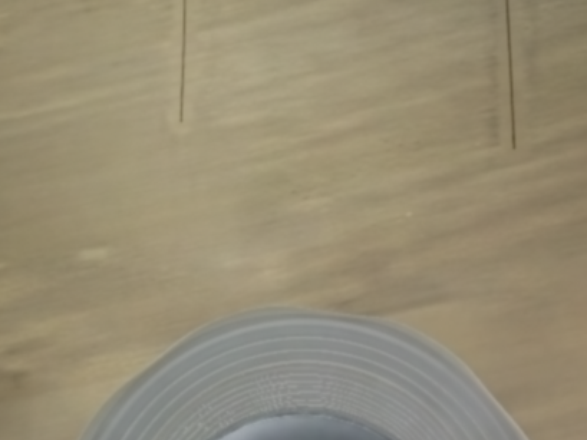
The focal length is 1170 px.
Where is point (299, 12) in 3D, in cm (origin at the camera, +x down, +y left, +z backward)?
(-5.7, -0.2, -31.8)

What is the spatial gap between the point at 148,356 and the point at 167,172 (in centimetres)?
4.9

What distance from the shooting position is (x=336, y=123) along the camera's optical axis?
12.21 inches

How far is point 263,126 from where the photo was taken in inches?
12.21

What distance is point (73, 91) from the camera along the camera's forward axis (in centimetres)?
31.3

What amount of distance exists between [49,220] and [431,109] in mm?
105

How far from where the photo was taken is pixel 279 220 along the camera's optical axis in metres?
0.304

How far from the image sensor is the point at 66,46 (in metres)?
0.316

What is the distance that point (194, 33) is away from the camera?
0.317 metres

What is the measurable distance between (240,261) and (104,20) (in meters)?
0.077

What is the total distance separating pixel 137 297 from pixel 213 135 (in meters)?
0.047

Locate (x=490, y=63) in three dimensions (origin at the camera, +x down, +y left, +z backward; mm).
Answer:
(-42, -53, -314)

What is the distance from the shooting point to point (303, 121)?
1.018 feet

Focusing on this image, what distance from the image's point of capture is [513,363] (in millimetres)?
294

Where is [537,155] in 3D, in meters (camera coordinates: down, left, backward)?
(-0.017, -0.064, -0.307)

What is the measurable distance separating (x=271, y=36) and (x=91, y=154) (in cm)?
5.8

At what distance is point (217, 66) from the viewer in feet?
1.032

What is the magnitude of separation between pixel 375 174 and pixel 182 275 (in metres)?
0.057
